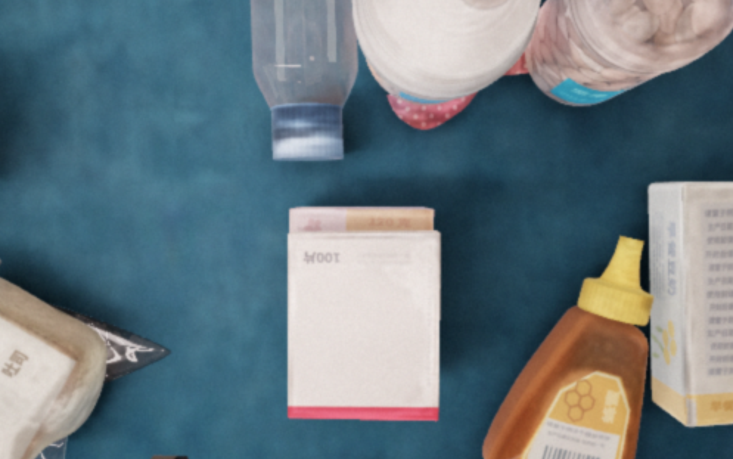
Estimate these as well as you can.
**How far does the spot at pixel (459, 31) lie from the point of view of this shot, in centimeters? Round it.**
About 23 cm from the camera.

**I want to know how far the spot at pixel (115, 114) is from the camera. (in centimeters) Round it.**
Around 34 cm.

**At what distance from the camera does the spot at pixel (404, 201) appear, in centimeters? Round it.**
Around 34 cm.

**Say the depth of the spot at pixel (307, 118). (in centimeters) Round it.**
The spot at pixel (307, 118) sits about 30 cm away.

